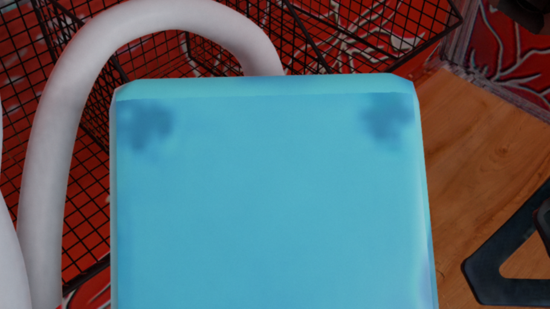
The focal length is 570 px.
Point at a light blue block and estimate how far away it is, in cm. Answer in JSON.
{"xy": [352, 191], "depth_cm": 8.3}
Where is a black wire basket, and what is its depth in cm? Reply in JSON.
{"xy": [444, 32], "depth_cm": 36.6}
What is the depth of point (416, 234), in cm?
8.3
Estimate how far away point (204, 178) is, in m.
0.083
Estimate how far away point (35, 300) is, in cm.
9.7
